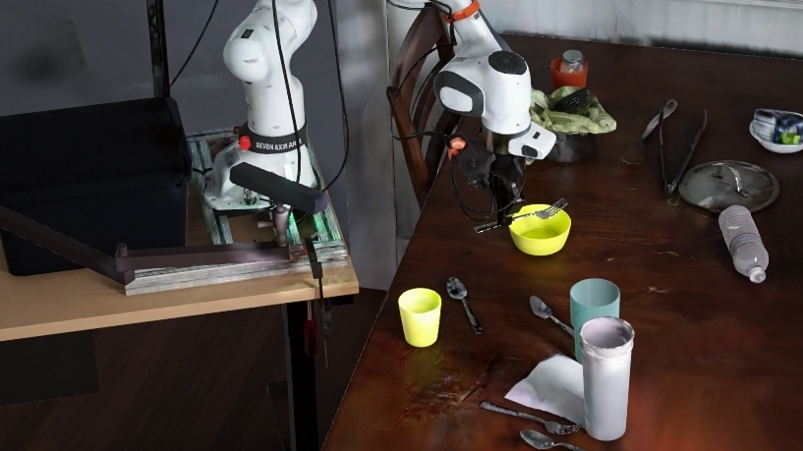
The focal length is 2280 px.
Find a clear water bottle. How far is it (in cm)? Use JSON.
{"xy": [736, 239], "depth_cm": 423.4}
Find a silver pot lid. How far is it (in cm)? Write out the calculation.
Location: (716, 191)
Endpoints: (678, 188), (779, 185)
Size in the image = √((779 - 678)² + (188 - 185)²) = 101 px
True size ≈ 19.6 cm
Depth = focal length · true size / size in the image = 2280 · 19.6 / 101 = 442.5 cm
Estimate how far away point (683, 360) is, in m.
4.022
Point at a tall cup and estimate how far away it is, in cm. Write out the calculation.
Location: (606, 357)
Endpoints: (606, 316), (606, 440)
Size in the image = 440 - 316 = 124 px
True size ≈ 21.4 cm
Depth = focal length · true size / size in the image = 2280 · 21.4 / 124 = 393.5 cm
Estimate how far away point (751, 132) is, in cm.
458.9
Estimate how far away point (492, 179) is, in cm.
426.8
